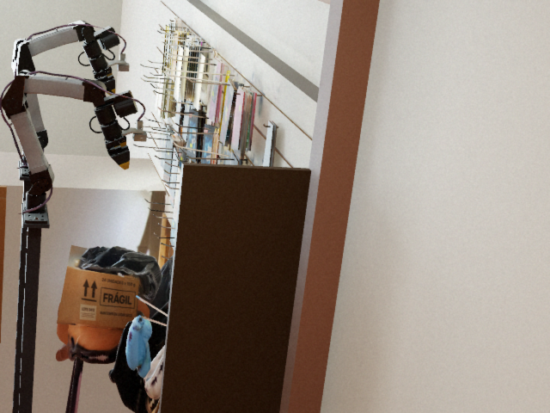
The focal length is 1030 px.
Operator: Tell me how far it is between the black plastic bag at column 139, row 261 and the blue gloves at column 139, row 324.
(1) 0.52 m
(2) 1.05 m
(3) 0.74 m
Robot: (2)
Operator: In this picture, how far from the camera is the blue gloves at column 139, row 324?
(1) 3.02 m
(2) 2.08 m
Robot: (1)
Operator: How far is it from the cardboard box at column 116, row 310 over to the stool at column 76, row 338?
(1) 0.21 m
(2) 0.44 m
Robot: (1)
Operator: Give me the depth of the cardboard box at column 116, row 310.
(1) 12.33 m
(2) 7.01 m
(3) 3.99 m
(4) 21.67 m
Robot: (3)
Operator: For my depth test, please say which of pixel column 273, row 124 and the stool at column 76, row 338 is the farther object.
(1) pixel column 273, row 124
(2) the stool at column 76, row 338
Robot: (2)
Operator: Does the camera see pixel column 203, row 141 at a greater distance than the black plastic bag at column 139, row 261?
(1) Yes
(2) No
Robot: (2)
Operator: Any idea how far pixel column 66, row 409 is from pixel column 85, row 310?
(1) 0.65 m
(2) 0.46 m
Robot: (1)
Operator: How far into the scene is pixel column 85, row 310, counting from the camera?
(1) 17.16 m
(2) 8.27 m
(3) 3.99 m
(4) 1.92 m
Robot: (3)
